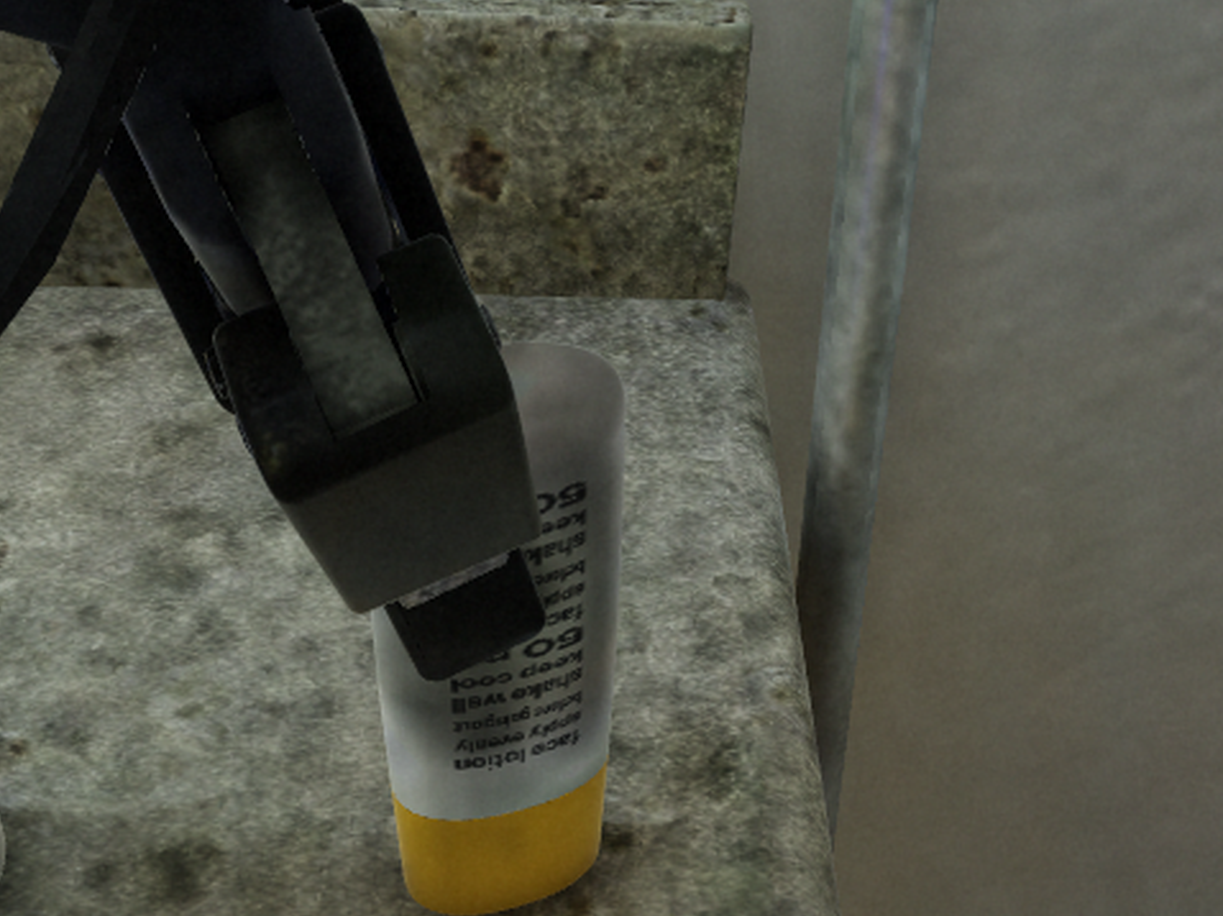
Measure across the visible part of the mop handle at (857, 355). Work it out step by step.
Real size ≈ 1.7 cm
Opposite edges: (819, 351), (892, 360)
Size in the image = √((892 − 819)² + (360 − 351)²) = 74 px
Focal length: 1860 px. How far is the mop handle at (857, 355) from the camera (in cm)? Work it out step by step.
Distance = focal length × real size / size in the image = 1860 × 1.7 / 74 = 42.7 cm
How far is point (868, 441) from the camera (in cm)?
44.5
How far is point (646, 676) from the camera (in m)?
0.397
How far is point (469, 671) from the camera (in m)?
0.299
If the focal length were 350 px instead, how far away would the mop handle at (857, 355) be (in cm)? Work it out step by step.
Distance = focal length × real size / size in the image = 350 × 1.7 / 74 = 8.0 cm
